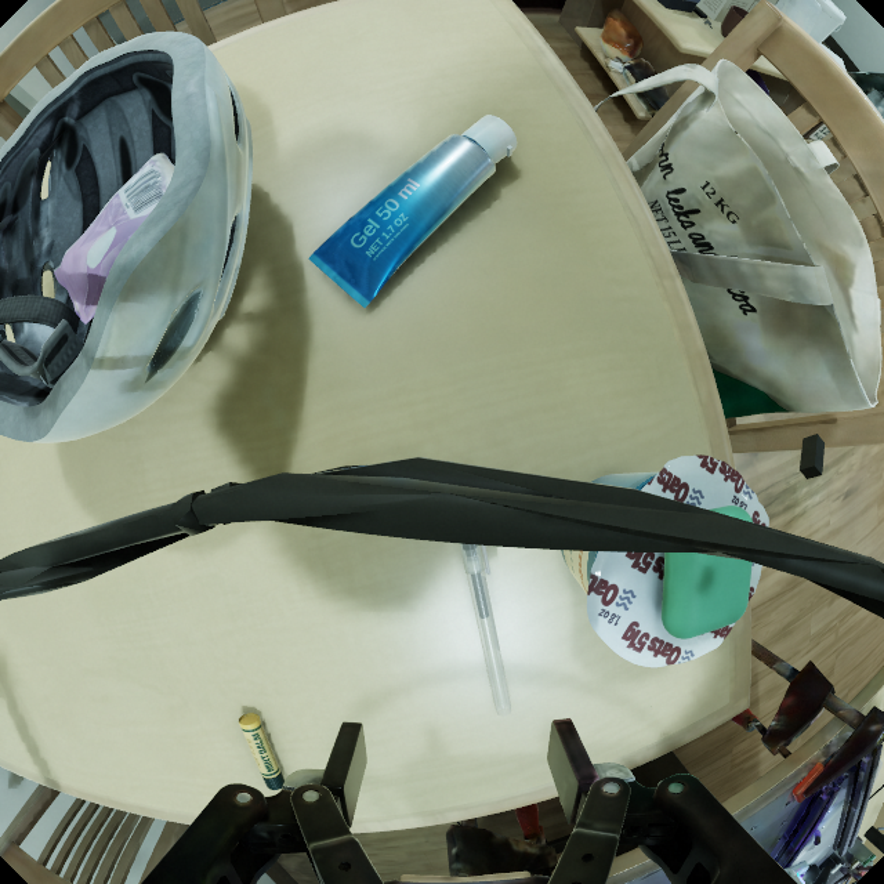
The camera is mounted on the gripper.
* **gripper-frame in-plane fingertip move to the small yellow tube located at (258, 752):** Left: 13.4 cm, down: 10.5 cm
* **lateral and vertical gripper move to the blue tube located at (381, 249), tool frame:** Left: 4.0 cm, up: 22.5 cm
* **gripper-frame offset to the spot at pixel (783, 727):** Right: 33.0 cm, down: 16.6 cm, forward: 11.6 cm
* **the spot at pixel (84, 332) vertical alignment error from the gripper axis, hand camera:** Up: 18.7 cm
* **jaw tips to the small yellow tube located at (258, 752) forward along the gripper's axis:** 9.0 cm
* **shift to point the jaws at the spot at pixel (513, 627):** Right: 3.8 cm, up: 0.0 cm
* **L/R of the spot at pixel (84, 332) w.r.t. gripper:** Left
